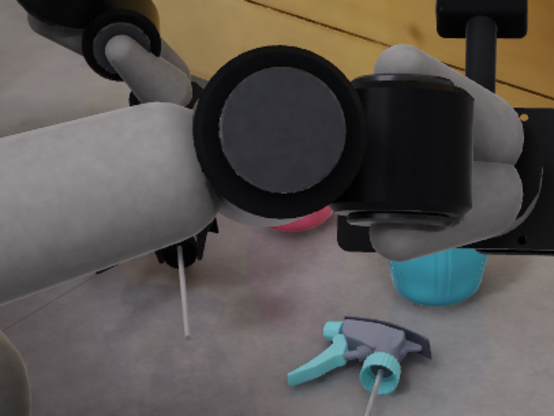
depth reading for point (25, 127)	1.6 m
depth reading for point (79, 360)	1.2 m
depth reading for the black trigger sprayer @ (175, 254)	1.3 m
